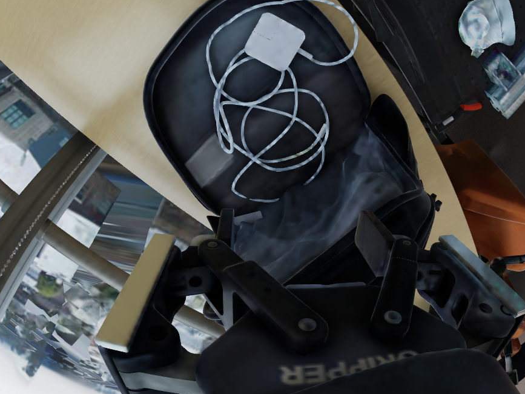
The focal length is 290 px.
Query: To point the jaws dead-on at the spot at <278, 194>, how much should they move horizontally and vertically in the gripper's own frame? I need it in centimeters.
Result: The gripper should go 1.5 centimeters right and 8.4 centimeters down.
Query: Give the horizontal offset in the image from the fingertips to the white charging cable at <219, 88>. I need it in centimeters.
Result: 6.6 centimeters left.
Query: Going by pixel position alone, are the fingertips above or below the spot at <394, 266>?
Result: In the image, the fingertips are above the spot at <394, 266>.
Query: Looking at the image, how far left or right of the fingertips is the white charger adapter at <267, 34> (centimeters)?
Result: Maybe 0.8 centimeters left.
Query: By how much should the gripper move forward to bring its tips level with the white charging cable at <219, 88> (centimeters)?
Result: 19.7 centimeters in the pointing direction.
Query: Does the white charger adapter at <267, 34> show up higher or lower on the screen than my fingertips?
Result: The white charger adapter at <267, 34> is higher in the photo.
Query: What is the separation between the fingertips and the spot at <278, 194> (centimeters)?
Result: Distance is 26.7 centimeters.
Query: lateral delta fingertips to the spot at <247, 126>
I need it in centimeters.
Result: Something like 3.2 centimeters left.
